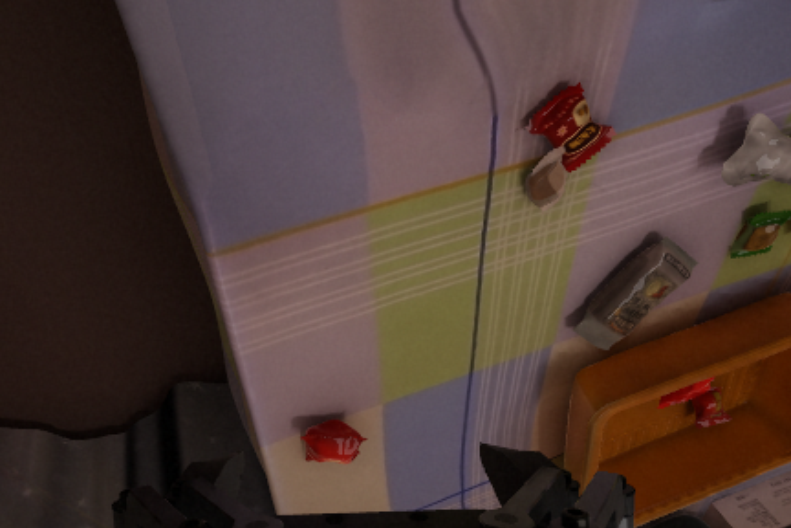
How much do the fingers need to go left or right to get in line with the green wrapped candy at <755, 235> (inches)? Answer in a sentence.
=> The off-center distance of the green wrapped candy at <755, 235> from the gripper centerline is 11.4 inches to the right.
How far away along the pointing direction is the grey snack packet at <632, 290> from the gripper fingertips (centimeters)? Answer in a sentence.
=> Projected onto the approach axis, the distance from the fingertips to the grey snack packet at <632, 290> comes to 16.3 centimeters.
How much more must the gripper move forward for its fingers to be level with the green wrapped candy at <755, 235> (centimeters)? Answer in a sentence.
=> The approach-axis offset between the TCP and the green wrapped candy at <755, 235> is 18.0 centimeters.
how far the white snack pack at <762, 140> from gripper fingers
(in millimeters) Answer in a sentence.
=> From the fingertips, the distance to the white snack pack at <762, 140> comes to 312 millimeters.
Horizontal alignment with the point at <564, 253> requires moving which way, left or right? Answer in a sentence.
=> With the gripper as reference, the point at <564, 253> sits to the right.
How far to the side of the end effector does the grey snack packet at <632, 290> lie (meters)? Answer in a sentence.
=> Compared with the fingertips, the grey snack packet at <632, 290> sits off to the side by 0.196 meters to the right.
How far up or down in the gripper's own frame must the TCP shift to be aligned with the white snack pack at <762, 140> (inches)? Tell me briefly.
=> Shift 5.9 inches up.
